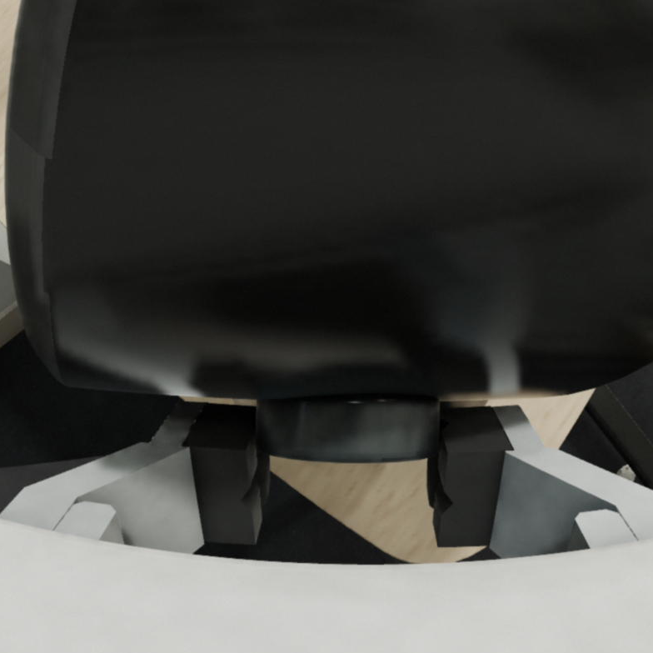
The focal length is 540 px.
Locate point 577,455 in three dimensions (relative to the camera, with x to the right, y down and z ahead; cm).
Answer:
(46.1, 24.9, 90.9)

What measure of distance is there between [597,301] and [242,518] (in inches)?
2.26

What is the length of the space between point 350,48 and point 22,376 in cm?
118.5

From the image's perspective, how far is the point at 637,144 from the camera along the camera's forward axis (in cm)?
4.0

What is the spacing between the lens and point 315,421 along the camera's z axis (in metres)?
0.07

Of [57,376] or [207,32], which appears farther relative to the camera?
[57,376]

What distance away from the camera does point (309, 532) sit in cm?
93.0

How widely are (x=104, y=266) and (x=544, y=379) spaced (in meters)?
0.06

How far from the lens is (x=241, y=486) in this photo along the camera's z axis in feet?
0.25

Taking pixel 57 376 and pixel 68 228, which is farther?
pixel 57 376

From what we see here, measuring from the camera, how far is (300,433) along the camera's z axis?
70mm

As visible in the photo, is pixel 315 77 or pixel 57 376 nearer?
pixel 315 77

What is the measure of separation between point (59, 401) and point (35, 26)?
112.3cm

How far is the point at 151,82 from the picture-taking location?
2.8 centimetres

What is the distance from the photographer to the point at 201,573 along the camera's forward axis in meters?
0.04

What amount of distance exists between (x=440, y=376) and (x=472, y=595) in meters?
0.03

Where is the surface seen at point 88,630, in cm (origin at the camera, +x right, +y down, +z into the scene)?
(-1.6, 2.1, 3.1)

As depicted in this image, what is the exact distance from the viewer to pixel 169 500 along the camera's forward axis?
0.07m

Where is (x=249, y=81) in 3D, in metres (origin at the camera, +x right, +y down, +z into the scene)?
(-0.005, -0.014, 0.029)

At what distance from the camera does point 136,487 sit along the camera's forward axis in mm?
65
